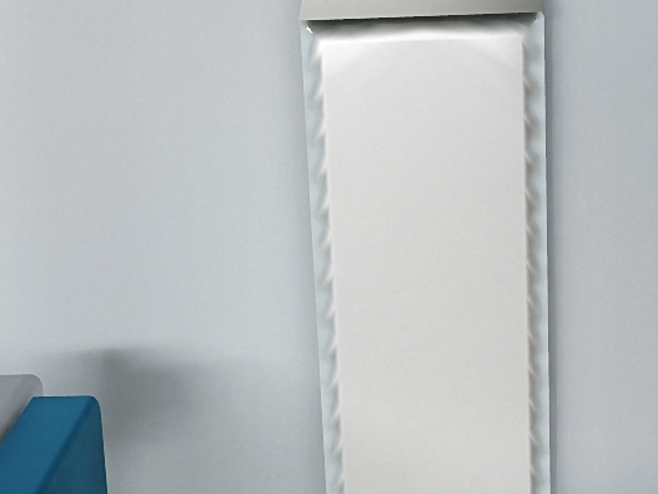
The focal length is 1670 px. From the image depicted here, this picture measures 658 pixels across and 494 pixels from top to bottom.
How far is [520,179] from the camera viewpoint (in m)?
0.09

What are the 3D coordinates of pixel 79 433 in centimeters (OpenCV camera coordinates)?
(-1.1, 0.8, 7.5)

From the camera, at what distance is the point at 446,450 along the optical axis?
0.09 metres

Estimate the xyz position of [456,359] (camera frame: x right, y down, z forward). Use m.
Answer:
(0.007, 0.006, 0.092)

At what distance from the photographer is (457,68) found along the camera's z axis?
0.288 feet

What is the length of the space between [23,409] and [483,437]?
0.03 meters

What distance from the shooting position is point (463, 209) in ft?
0.29

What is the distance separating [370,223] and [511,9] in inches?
0.53

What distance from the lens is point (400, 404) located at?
0.303ft

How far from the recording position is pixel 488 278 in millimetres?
90

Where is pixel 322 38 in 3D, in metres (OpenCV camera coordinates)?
(0.000, -0.011, 0.088)

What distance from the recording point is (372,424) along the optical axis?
9.3 cm

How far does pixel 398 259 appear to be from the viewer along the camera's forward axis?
0.297 ft

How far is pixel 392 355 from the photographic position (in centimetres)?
9.2
